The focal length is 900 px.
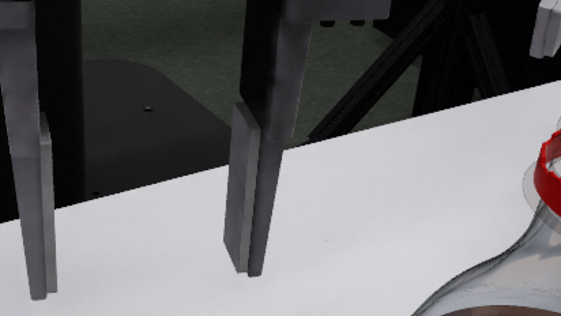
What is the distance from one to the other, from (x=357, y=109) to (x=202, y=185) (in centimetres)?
135.6

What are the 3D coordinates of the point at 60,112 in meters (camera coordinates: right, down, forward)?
(-0.179, -0.037, 0.728)

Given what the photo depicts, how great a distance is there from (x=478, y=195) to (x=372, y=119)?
157.7 cm

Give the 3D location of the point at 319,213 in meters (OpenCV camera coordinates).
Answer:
(0.017, 0.024, 0.391)

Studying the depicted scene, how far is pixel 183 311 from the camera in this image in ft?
1.07

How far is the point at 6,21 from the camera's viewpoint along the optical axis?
19.5 centimetres

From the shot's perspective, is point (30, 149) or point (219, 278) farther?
point (219, 278)

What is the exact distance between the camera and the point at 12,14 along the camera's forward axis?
0.20m

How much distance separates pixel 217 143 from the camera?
0.98m

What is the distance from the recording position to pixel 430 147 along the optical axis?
17.85 inches

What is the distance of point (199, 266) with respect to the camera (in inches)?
13.78

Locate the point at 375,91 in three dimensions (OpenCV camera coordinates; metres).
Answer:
(0.184, -0.128, 1.757)

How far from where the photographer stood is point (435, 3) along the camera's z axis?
1746mm

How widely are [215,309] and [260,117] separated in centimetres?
11.2

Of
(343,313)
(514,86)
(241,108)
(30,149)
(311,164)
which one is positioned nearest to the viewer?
(30,149)

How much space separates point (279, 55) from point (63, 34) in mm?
512

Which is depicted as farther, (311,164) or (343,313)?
(311,164)

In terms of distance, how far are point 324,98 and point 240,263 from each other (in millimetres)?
1805

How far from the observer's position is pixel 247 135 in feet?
0.80

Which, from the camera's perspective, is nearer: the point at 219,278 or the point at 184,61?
the point at 219,278

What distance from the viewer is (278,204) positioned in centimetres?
39.4

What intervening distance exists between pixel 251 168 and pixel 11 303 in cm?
12.7

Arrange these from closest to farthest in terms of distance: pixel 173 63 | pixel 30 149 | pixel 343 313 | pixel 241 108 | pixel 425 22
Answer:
pixel 30 149, pixel 241 108, pixel 343 313, pixel 425 22, pixel 173 63
